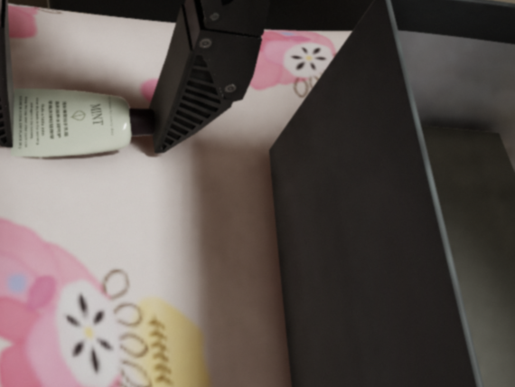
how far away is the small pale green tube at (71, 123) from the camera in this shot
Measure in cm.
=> 21 cm
